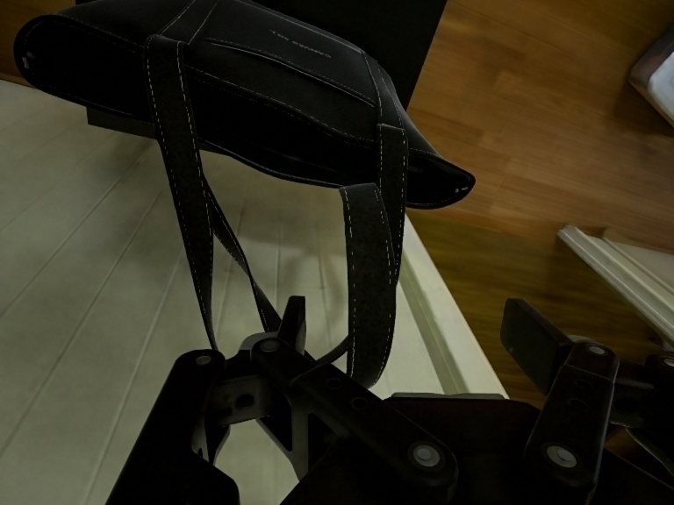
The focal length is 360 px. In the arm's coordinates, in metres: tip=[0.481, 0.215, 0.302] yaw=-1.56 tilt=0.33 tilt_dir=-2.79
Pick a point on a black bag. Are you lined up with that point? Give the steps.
Black bag: at (197, 49)
Where the gripper would land: (338, 134)
Gap right in the picture ≈ -0.135 m
Gap up in the picture ≈ 0.073 m
Picture right, in the arm's axes = (cos(yaw), sin(yaw)) = (cos(-1.56), sin(-1.56)) = (0.011, -1.000)
Picture up, in the arm's axes = (-sin(yaw), cos(yaw)) = (1.000, 0.011)
Move = gap right · picture right + gap up · picture up = -0.135 · (0.011, -1.000) + 0.073 · (1.000, 0.011) = (0.072, 0.136) m
Target = tip + move = (0.481, 0.215) + (0.072, 0.136) = (0.553, 0.351) m
Distance to move = √(0.072² + 0.136²) = 0.154 m
Lined up (within 0.02 m)? 0.154 ≥ 0.02, so no
